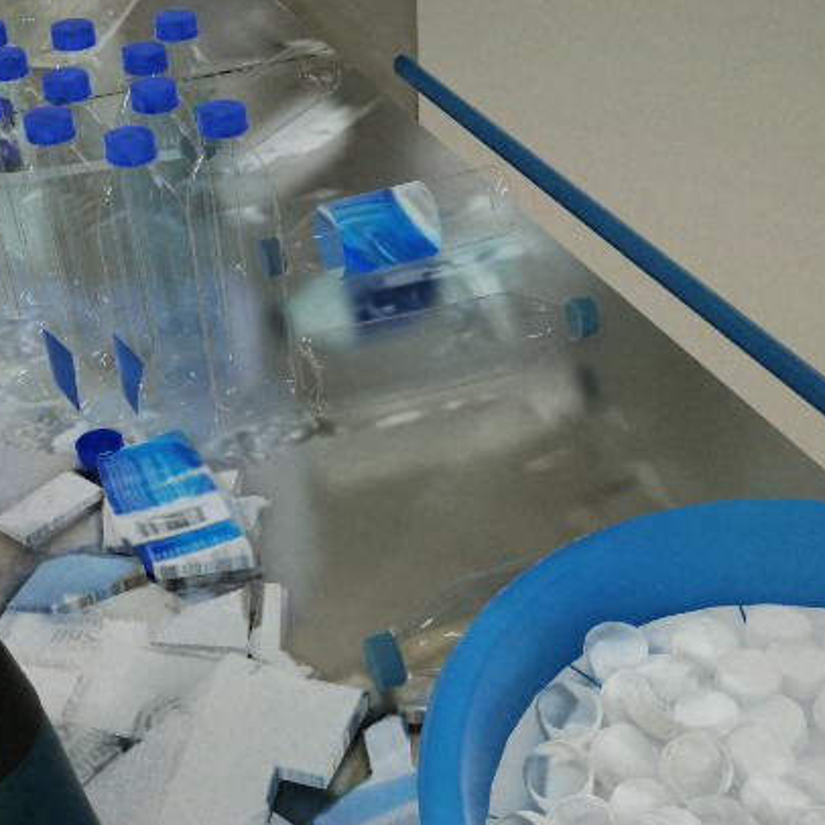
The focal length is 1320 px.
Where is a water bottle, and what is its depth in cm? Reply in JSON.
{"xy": [131, 246], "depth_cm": 73.9}
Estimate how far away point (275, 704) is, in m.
0.657
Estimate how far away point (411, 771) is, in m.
0.630
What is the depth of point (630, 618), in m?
0.638
